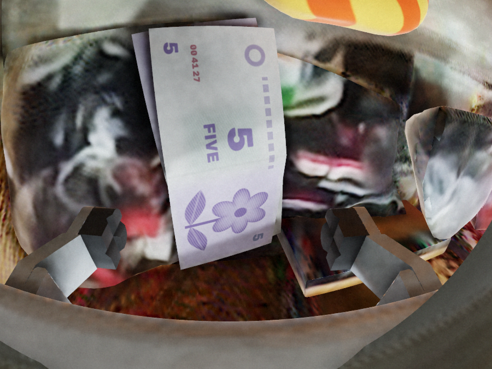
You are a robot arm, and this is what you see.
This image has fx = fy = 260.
[request] Measure the gap from the fingertips to the banknote @ (241, 92).
(A) 14 cm
(B) 6 cm
(C) 9 cm
(D) 4 cm
[reply] (B) 6 cm
[request] Measure the gap from the fingertips to the spot at (453, 80).
(A) 7 cm
(B) 22 cm
(C) 12 cm
[reply] (B) 22 cm
